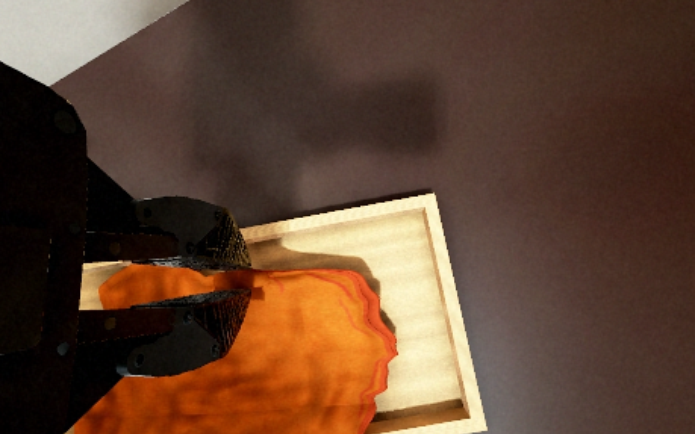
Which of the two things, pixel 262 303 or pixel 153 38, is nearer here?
pixel 262 303

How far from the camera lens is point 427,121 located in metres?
0.25

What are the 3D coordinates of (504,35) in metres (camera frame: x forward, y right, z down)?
(0.261, 0.129, -0.148)

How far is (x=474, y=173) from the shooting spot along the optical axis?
0.796ft

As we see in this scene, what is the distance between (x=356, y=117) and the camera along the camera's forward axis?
0.852ft

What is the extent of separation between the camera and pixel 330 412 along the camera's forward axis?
0.20 meters

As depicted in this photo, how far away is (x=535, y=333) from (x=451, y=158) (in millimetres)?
139

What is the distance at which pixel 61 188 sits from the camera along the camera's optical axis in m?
0.07

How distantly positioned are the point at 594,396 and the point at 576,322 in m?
0.05

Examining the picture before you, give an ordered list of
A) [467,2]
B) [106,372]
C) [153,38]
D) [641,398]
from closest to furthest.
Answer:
[106,372] < [641,398] < [467,2] < [153,38]

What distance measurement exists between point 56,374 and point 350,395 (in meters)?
0.17

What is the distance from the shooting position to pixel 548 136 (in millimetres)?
242

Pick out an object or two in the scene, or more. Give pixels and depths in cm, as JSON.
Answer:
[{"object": "wooden tray wall", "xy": [270, 232], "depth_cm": 22.4}]

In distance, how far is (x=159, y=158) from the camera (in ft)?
0.88

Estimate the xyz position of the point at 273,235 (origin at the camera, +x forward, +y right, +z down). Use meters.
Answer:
(0.225, -0.051, 0.013)

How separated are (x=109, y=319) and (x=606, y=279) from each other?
0.28 meters

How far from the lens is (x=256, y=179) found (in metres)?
0.26

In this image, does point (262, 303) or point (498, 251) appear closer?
point (262, 303)
